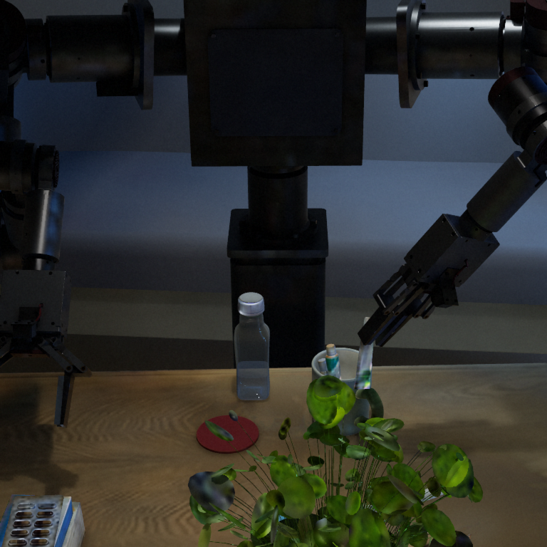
Q: what depth is the green potted plant near (397, 494) at
Give it in cm. Digits only.
A: 110
Q: Depth to the clear plastic water bottle near (246, 361), please. Give it in cm. Digits only.
A: 168
Q: From this vantage point, how far off is the surface at (354, 409) (cm)? Digits only.
A: 161
Q: I want to know how far the tube near (364, 372) is from the clear plastic water bottle near (246, 361). Give it in cm. Digits only.
A: 23
Q: Find the depth of the tube near (364, 372). Give it in cm. Digits only.
A: 152
Q: From this vantage point, how far off is the surface at (525, 52) (cm)? Digits only.
A: 172
Q: How far does the green potted plant near (397, 494) sit from the surface at (354, 409) (cm)? Digits only.
A: 51
Q: Which is farther away in this picture, the surface at (432, 528) or the surface at (465, 64)?
A: surface at (465, 64)
